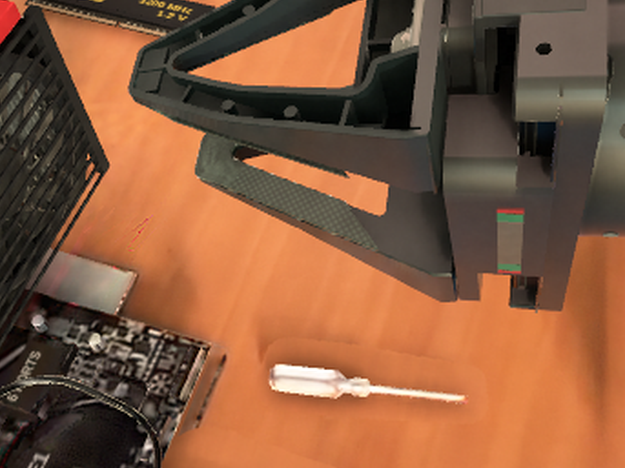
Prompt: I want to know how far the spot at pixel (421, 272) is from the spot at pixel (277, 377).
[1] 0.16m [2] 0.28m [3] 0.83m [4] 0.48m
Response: [1]

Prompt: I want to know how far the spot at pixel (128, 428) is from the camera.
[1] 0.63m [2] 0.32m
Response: [2]

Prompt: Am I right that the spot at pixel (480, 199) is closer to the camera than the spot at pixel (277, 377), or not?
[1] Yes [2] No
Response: [1]

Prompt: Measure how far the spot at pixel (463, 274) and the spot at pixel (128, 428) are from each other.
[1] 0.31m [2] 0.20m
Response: [2]

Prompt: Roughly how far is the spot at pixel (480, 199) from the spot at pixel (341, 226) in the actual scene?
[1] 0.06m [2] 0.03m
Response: [1]

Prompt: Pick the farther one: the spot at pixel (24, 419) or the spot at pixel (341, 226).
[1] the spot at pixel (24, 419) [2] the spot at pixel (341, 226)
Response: [1]

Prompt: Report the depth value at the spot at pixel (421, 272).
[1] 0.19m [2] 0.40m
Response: [1]

